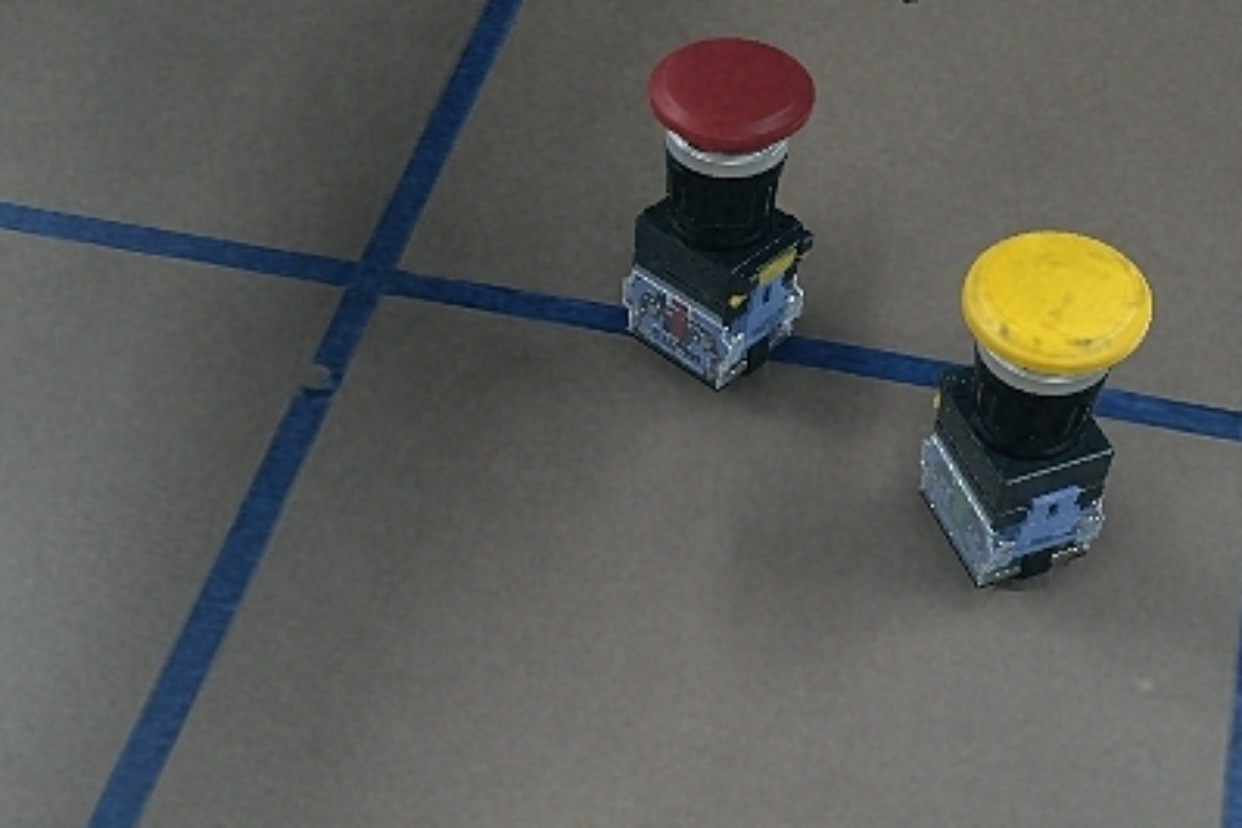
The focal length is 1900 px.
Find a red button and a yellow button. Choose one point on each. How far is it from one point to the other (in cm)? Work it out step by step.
Red button: pixel (726, 141), depth ≈ 42.6 cm
Yellow button: pixel (1031, 325), depth ≈ 38.7 cm
Difference across the image ≈ 7.6 cm
Depth difference = 42.6 - 38.7 = 3.9 cm
Total distance = √(difference across the image² + depth difference²) = √(7.6² + 3.9²) = 8.5 cm
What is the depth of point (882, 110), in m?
0.55
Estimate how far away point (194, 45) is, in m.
0.58
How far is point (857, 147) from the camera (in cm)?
54.1
